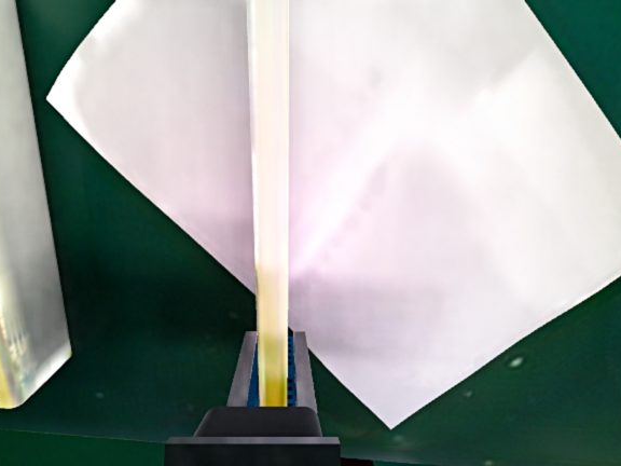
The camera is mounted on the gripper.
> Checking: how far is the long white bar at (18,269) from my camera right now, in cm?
13.0 centimetres
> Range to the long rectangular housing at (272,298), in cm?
10.7 centimetres
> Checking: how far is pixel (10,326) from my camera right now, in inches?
5.0 inches
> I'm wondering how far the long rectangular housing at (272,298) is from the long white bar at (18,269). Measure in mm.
125 millimetres
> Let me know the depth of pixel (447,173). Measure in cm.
15.5 centimetres
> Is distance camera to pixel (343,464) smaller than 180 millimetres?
no
